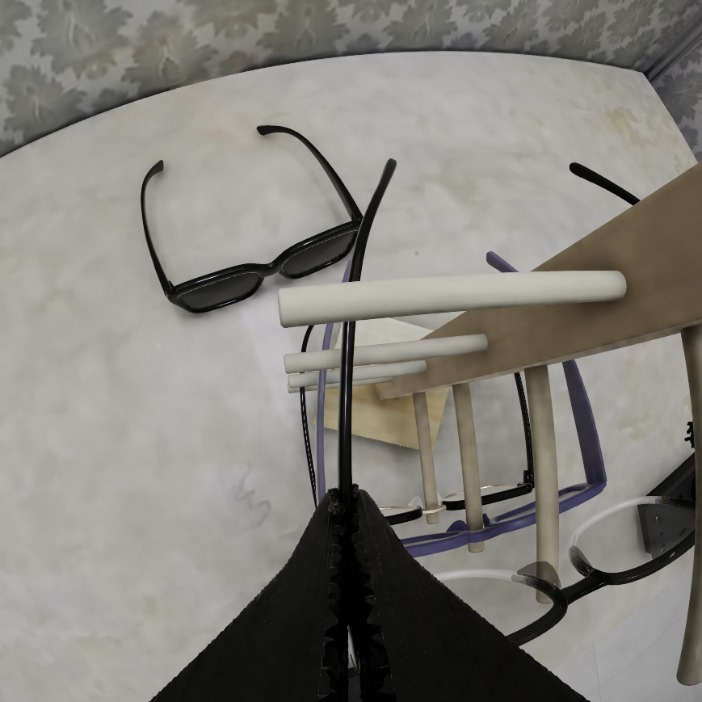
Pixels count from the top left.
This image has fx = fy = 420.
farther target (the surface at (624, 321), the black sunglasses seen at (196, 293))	the black sunglasses seen at (196, 293)
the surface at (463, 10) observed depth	14 inches
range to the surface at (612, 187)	5 inches
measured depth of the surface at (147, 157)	13 inches
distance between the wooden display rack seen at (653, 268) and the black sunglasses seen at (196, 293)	11 inches
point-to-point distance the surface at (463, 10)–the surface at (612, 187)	16 inches
